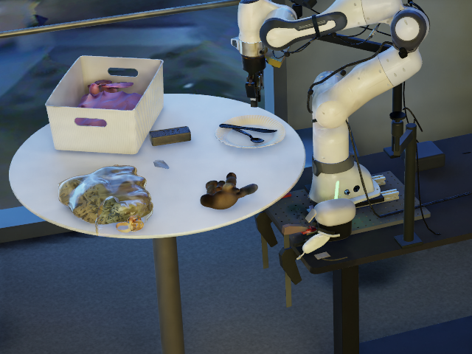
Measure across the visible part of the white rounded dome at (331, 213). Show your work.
Physical size ≈ 13.4 cm
Edges: (320, 202), (351, 232)
Apparent size = √((351 − 320)² + (232 − 202)²) = 43 px
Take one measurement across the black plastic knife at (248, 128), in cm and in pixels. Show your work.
Physical size ≈ 18.4 cm
Edges: (219, 125), (275, 132)
Apparent size = √((275 − 219)² + (132 − 125)²) = 56 px
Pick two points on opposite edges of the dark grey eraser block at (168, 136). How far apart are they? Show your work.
Physical size ≈ 13.1 cm
Edges: (149, 139), (190, 133)
Apparent size = √((190 − 149)² + (139 − 133)²) = 41 px
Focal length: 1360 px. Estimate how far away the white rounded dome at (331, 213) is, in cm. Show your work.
Depth = focal length × physical size / apparent size = 1360 × 13.4 / 43 = 423.8 cm
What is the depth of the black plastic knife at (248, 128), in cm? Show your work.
Depth = focal length × physical size / apparent size = 1360 × 18.4 / 56 = 446.9 cm
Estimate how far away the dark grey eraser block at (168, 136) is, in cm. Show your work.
Depth = focal length × physical size / apparent size = 1360 × 13.1 / 41 = 434.5 cm
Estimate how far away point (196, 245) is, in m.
5.82
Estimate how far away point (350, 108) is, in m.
4.04
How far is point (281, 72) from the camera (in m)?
5.86
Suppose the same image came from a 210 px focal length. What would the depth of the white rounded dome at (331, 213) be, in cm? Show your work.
Depth = focal length × physical size / apparent size = 210 × 13.4 / 43 = 65.4 cm
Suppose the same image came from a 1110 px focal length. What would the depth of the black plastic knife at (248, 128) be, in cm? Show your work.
Depth = focal length × physical size / apparent size = 1110 × 18.4 / 56 = 364.7 cm
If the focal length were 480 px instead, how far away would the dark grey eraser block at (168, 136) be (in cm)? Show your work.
Depth = focal length × physical size / apparent size = 480 × 13.1 / 41 = 153.4 cm
